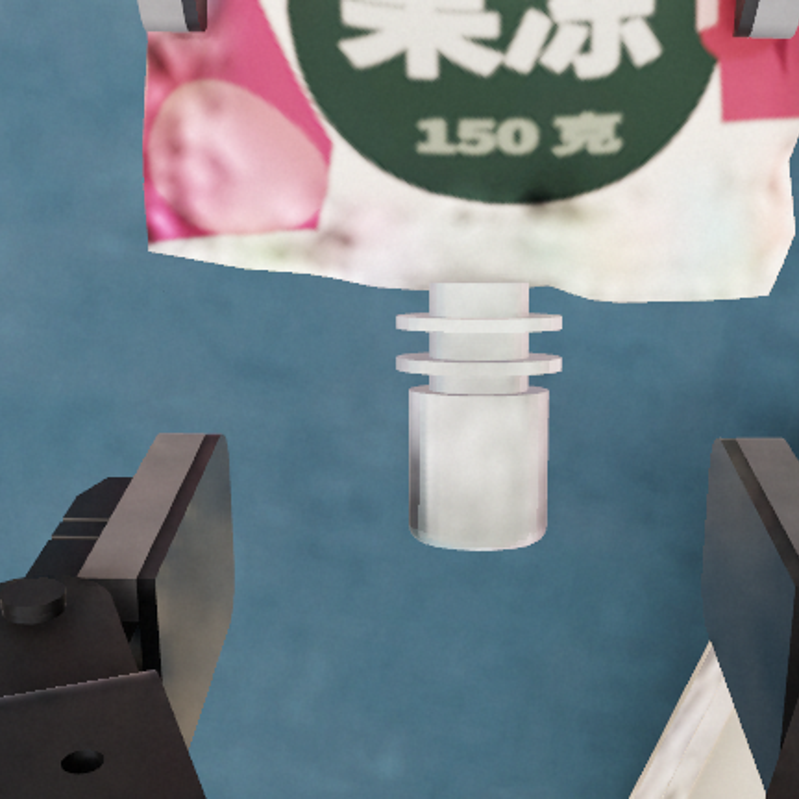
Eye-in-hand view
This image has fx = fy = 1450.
<question>Teleop check — nudging the hand 1 cm forward, would it still be short of point (409, 47)? Write 1 for yes and 0 for no.</question>
<answer>1</answer>
<question>Teleop check — nudging the hand 5 cm forward, would it still be short of point (470, 128)? Write 1 for yes and 0 for no.</question>
<answer>0</answer>
<question>Teleop check — nudging the hand 2.1 cm forward, would it still be short of point (265, 86)? Write 1 for yes and 0 for no.</question>
<answer>1</answer>
<question>left or right of the jaws: point (265, 86)</question>
<answer>Left.</answer>
<question>You're looking through the wrist camera. How would you move to aim straight at point (470, 128)? Roughly is fine.</question>
<answer>Right: 0 cm, then up: 4 cm.</answer>
<question>What planar nudge makes the fingers point straight at point (409, 47)? Roughly is fine.</question>
<answer>Left: 1 cm, then up: 5 cm.</answer>
